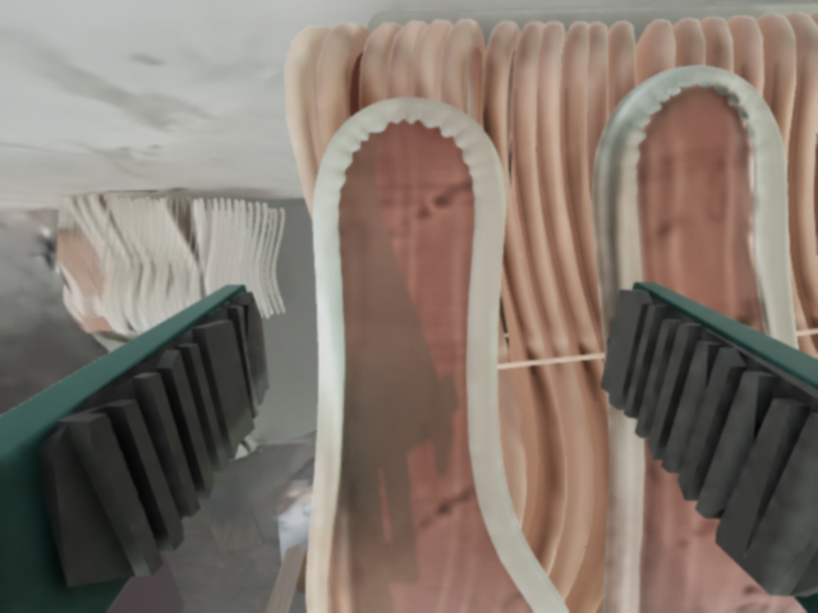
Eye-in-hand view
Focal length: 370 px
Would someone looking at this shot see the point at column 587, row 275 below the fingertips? no
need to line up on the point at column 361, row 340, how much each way 0.8 in to the left and 0.5 in down
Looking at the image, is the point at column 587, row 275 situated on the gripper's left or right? right
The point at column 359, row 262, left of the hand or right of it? left
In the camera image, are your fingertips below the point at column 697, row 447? no
